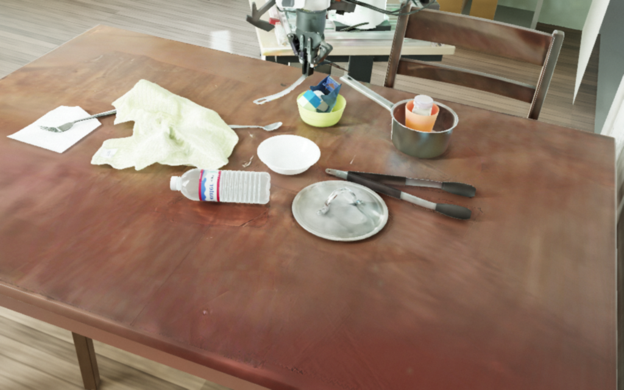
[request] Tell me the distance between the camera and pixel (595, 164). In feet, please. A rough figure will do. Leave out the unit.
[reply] 5
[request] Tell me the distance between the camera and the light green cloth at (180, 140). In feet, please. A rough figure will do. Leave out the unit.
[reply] 5
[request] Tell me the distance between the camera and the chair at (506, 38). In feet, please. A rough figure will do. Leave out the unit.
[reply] 5
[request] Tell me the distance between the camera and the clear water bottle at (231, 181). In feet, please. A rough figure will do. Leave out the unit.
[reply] 4
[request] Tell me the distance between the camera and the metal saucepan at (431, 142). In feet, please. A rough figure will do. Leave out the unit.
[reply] 5
